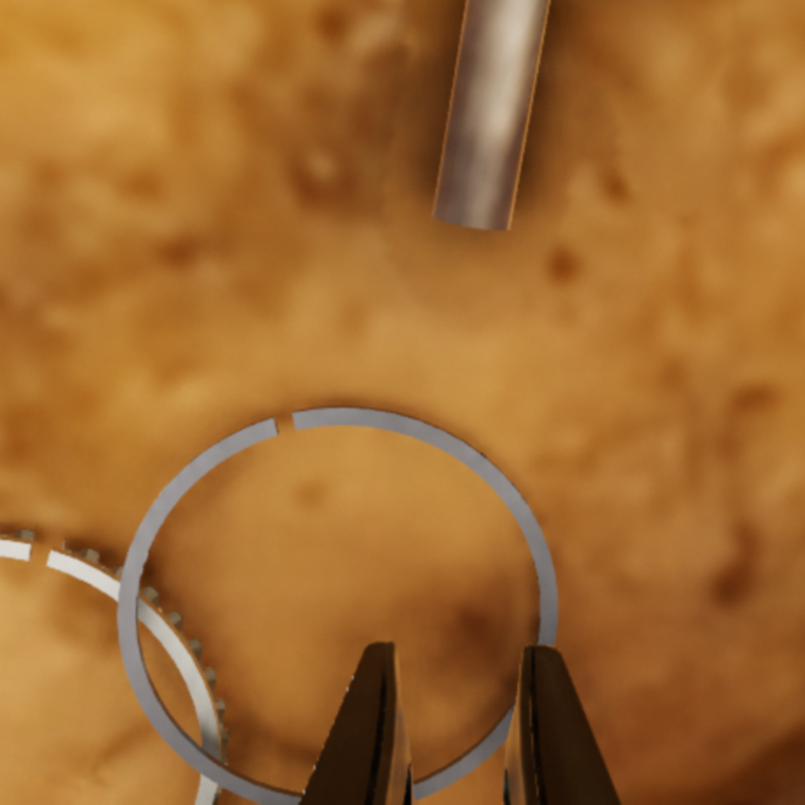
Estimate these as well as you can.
**Does the ray from the fingers go within 3 centimetres of the bolt seen at column 497, row 2? Write 1 for yes and 0 for no.**
0

**Distance between end-effector fingertips and the toothed metal ring seen at column 218, row 701 (cm)? Answer in a sentence.**
The Euclidean distance from the gripper fingertips to the toothed metal ring seen at column 218, row 701 is 3.2 centimetres.

**How far is the bolt seen at column 497, row 2 in front of your fingers, counting only the gripper's forward direction (cm)? Answer in a sentence.**
To be level with the bolt seen at column 497, row 2, the gripper must still advance 3.0 centimetres.

**The gripper tips — how far from the spot at column 215, row 617 (cm)? Answer in a sentence.**
Right now, the spot at column 215, row 617 is 3.1 centimetres from the gripper tips.

**Tell me the gap between the fingertips and the spot at column 220, row 349. Answer in cm. Answer in a sentence.**
Measured from the fingertips, the spot at column 220, row 349 is 4.7 centimetres away.

